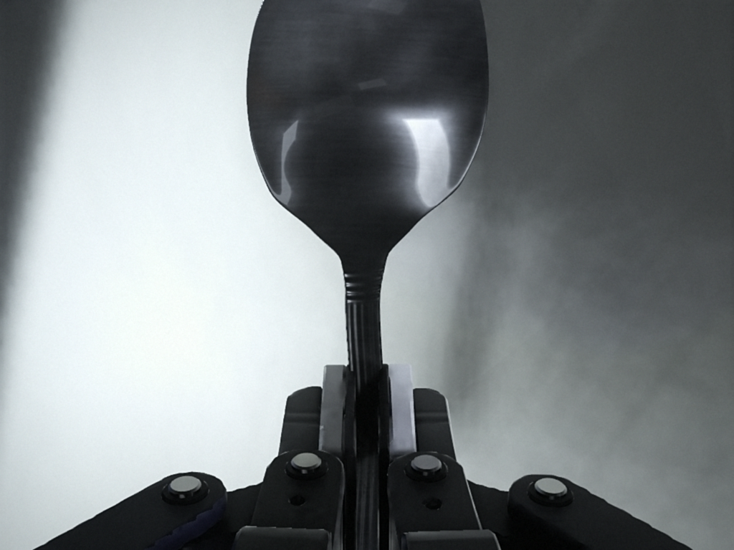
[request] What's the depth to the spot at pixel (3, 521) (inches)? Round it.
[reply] Its depth is about 12 in.
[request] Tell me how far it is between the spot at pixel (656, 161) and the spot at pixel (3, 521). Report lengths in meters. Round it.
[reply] The distance is about 0.25 m.
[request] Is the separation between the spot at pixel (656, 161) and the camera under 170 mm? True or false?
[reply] False.
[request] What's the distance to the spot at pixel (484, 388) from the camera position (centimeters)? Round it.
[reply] 29 cm or so.
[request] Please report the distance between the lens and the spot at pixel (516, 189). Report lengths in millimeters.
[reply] It's roughly 271 mm from the lens.
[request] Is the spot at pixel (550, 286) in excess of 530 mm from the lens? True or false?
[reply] False.
